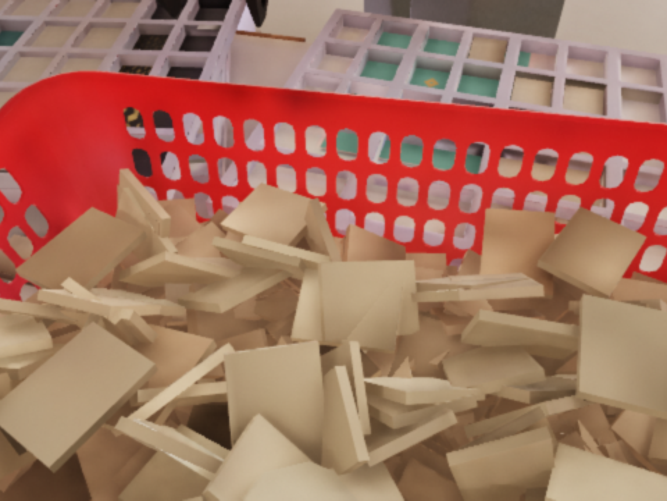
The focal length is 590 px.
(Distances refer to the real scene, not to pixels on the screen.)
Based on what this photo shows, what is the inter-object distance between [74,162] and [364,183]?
7.04 inches

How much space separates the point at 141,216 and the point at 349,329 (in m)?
0.128

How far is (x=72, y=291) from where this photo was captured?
268mm

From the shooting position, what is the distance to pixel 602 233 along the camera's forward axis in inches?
12.05

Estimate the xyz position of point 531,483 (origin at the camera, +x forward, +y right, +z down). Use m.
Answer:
(0.229, 0.078, 0.092)

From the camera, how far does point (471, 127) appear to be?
0.319m

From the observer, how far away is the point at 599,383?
0.228 metres

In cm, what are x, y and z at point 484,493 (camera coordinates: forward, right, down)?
(23.0, 5.9, 9.6)

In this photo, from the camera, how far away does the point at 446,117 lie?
319mm

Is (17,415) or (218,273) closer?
(17,415)

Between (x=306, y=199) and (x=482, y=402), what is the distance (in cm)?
14.6

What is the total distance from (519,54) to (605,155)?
0.375 meters

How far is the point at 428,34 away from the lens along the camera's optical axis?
2.194 ft

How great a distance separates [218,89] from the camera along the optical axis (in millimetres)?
337

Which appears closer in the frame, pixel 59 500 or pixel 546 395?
pixel 546 395

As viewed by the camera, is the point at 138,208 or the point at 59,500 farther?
the point at 138,208

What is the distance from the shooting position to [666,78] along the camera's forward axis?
583 millimetres
